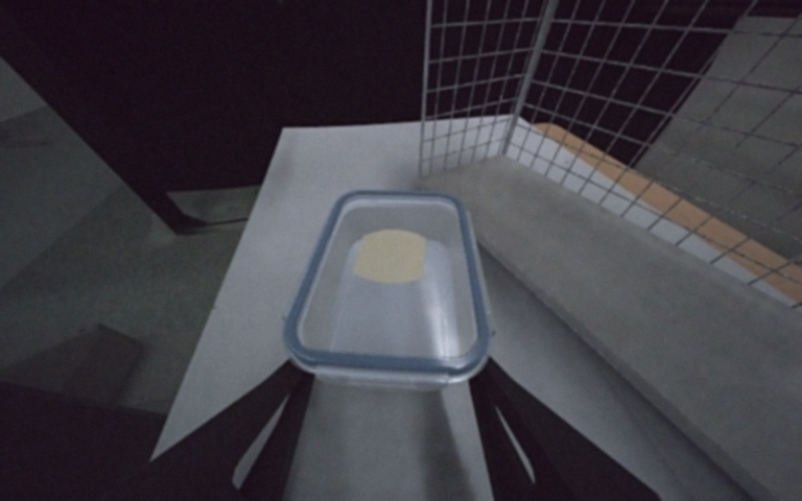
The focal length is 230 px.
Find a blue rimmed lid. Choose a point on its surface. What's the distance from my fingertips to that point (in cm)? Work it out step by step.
Where the fingertips would meet: pixel (390, 350), depth ≈ 12.6 cm
Blue rimmed lid: pixel (381, 271), depth ≈ 11.7 cm
Ahead = object depth − fingertip depth = 11.7 − 12.6 = -0.9 cm
Right of the fingertips ≈ -0.4 cm
Down from the fingertips ≈ -4.2 cm
Distance = √(ahead² + right² + down²) = √((-0.9)² + (-0.4)² + (-4.2)²) = 4.3 cm
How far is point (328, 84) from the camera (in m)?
1.005
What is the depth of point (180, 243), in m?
1.157
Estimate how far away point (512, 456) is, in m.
0.093
